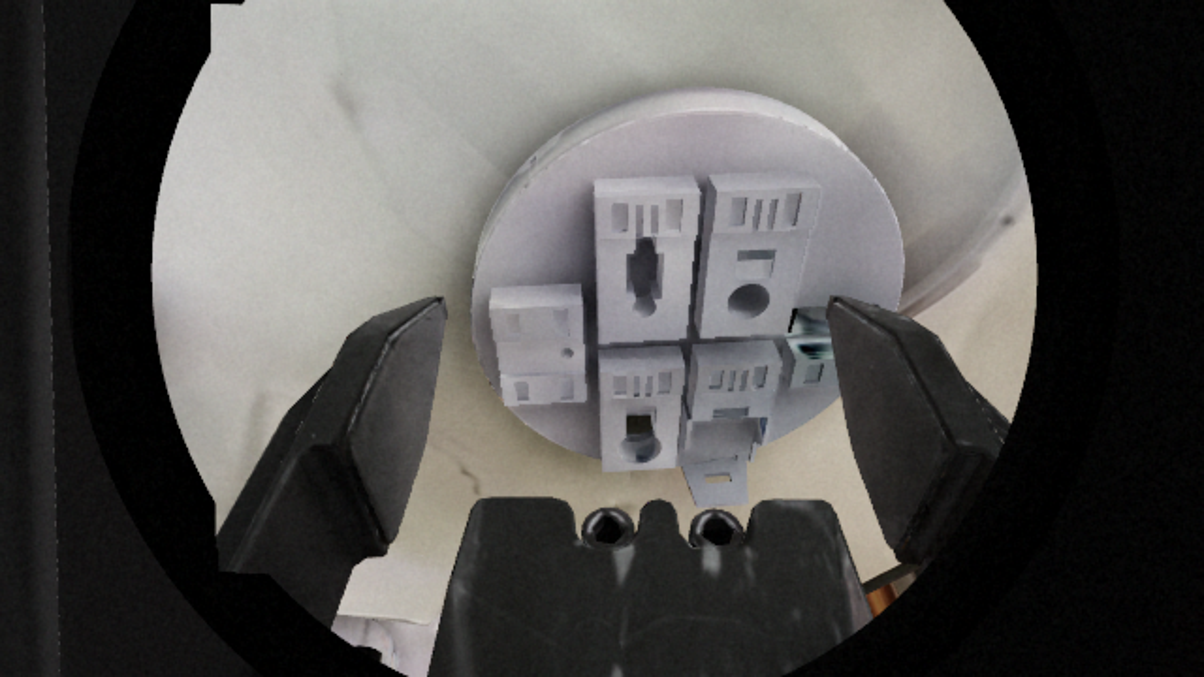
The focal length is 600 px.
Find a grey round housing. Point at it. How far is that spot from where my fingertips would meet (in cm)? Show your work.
Where the fingertips would meet: at (635, 303), depth ≈ 13.3 cm
Grey round housing: at (614, 283), depth ≈ 13.0 cm
Forward = object depth - fingertip depth = 13.0 - 13.3 = -0.3 cm
Right of the fingertips ≈ -0.5 cm
Down from the fingertips ≈ -0.4 cm
Straight-line distance = sqrt(forward^2 + right^2 + down^2) = sqrt((-0.3)^2 + (-0.5)^2 + (-0.4)^2) = 0.7 cm
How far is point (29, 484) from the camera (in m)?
0.014
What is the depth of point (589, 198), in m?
0.126
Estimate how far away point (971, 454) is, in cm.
8.2
